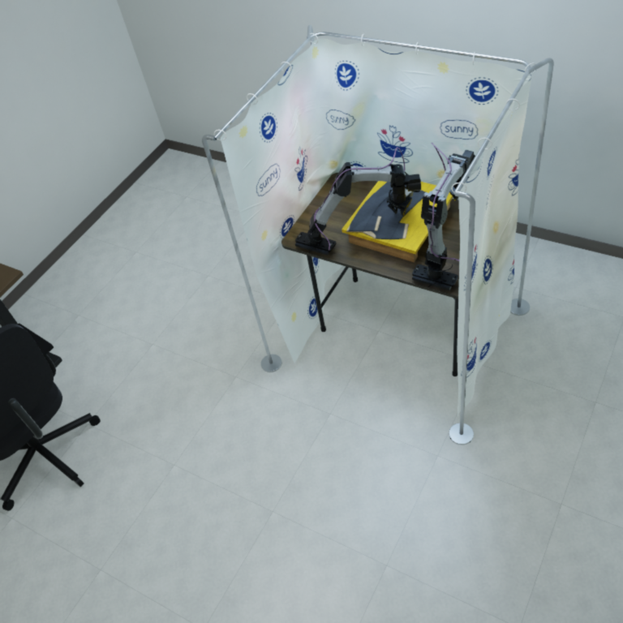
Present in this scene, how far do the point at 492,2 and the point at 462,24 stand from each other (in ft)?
0.653

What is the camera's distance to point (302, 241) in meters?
3.429

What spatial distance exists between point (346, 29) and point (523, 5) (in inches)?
39.37

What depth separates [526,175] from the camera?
4.012 m

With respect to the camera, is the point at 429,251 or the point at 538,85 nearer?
the point at 429,251

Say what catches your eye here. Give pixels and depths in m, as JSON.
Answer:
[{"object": "board", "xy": [418, 235], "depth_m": 3.254}]

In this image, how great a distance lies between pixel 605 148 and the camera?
3648mm

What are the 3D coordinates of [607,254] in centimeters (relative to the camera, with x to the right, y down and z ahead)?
(175.0, -33.8, 412.5)

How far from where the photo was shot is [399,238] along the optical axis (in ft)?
10.679

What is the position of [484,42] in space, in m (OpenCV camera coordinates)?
(0.879, -1.365, 3.546)

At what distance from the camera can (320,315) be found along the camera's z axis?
154.84 inches

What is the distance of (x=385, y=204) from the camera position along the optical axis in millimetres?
3418

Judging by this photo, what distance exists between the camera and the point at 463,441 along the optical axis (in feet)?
11.328

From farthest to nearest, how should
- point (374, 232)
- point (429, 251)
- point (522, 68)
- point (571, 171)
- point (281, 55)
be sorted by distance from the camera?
1. point (281, 55)
2. point (571, 171)
3. point (522, 68)
4. point (374, 232)
5. point (429, 251)

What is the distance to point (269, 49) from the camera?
13.967 ft

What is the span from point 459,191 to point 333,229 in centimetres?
122.3

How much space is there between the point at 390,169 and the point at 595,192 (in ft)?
4.737
